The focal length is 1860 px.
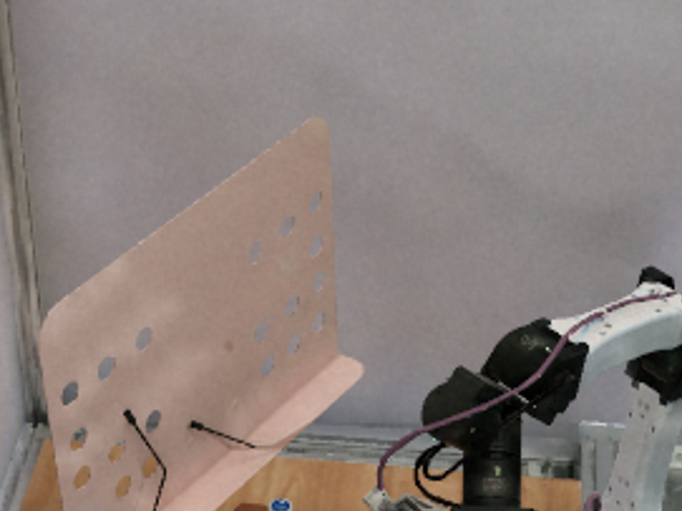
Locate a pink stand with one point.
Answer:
(207,283)

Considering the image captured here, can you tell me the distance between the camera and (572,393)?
5.899 feet

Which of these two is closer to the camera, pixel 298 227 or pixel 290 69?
pixel 298 227

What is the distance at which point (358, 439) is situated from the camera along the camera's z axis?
8.202 feet

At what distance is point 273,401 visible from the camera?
1.842 m

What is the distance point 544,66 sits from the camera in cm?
217.8

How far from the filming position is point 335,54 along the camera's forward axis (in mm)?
2190

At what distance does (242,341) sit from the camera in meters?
1.760

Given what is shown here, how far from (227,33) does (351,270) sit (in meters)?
0.365

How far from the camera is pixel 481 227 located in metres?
2.317

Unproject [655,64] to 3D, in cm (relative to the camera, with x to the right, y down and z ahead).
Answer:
(36.5, -22.2, 216.5)

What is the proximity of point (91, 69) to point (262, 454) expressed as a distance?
0.640 metres

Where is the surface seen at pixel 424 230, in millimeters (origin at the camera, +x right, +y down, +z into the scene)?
(104, -31, 2326)

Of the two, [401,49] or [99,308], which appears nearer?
[99,308]

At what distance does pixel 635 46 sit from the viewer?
2154 mm

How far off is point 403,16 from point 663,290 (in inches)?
18.45

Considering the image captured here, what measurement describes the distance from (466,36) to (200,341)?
63.4 centimetres

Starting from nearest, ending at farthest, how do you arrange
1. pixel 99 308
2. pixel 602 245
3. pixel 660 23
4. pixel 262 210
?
pixel 99 308 → pixel 262 210 → pixel 660 23 → pixel 602 245
